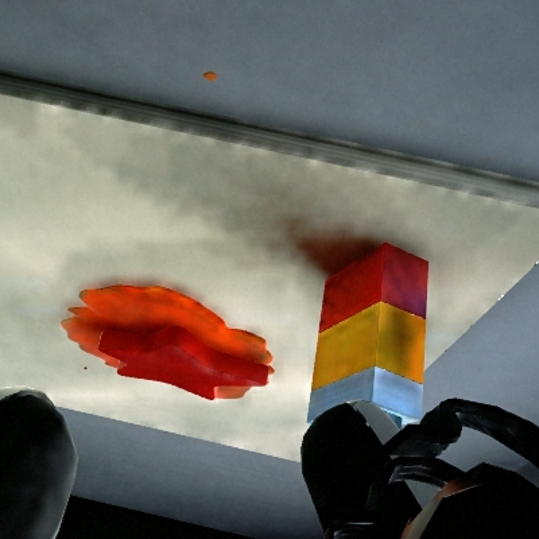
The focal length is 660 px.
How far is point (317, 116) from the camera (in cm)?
16.5
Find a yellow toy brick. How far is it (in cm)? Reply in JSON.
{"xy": [400, 355], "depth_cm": 17.7}
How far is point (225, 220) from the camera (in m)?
0.200
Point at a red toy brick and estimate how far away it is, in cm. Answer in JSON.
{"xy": [400, 270], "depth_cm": 18.8}
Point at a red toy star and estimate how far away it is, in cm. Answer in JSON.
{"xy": [170, 355], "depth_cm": 27.1}
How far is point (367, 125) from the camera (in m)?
0.164
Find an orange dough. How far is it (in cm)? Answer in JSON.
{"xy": [175, 311], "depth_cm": 25.6}
